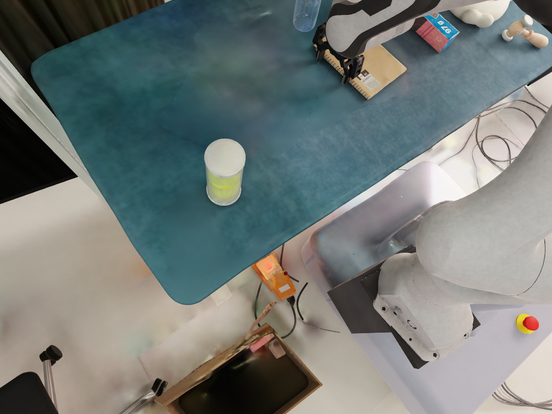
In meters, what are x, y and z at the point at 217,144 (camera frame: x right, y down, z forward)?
(-0.111, -0.119, 0.723)

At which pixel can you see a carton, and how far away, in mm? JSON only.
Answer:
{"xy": [261, 385], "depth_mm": 995}

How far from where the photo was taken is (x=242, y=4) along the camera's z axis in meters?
1.05

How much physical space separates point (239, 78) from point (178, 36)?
20.3 cm

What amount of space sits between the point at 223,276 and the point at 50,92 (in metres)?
0.61

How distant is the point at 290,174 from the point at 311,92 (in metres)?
0.24

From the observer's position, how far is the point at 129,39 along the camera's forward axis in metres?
0.98

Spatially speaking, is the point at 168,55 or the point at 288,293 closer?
the point at 168,55

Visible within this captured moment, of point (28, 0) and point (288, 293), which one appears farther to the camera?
point (288, 293)

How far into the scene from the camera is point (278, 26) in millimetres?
1035

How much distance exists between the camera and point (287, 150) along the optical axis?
916 mm

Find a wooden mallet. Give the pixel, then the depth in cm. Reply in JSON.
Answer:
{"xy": [527, 22], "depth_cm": 102.5}

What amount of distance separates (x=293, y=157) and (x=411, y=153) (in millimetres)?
298

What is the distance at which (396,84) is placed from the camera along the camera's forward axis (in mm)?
1010

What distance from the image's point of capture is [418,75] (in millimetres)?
1025

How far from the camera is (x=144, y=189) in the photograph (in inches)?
33.50

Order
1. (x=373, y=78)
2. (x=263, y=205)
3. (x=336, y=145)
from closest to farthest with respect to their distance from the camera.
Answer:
(x=263, y=205), (x=336, y=145), (x=373, y=78)

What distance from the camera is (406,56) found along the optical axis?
1.04 meters

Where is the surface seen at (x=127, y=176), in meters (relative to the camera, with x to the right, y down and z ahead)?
(-0.335, -0.068, 0.857)

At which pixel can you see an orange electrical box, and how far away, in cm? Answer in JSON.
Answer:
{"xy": [278, 279], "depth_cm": 145.0}
